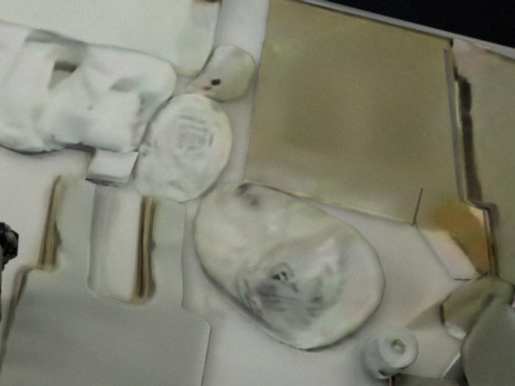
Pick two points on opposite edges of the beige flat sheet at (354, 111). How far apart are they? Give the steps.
True size ≈ 51.6 cm
Opposite edges: (255, 87), (451, 136)
Size in the image = √((451 - 255)² + (136 - 87)²) = 202 px
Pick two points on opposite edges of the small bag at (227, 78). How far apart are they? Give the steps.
True size ≈ 11.4 cm
Opposite edges: (207, 63), (245, 92)
Size in the image = √((245 - 207)² + (92 - 63)²) = 48 px
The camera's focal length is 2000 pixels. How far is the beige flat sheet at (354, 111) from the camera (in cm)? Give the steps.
Depth = focal length · true size / size in the image = 2000 · 51.6 / 202 = 510.9 cm
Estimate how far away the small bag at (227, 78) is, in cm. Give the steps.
Depth = focal length · true size / size in the image = 2000 · 11.4 / 48 = 475.0 cm
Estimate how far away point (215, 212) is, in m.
4.651
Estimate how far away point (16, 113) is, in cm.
456.3
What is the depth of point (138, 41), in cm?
468.6
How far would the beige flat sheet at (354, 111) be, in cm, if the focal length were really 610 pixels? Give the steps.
Depth = focal length · true size / size in the image = 610 · 51.6 / 202 = 155.8 cm
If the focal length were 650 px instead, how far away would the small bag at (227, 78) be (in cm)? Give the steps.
Depth = focal length · true size / size in the image = 650 · 11.4 / 48 = 154.4 cm
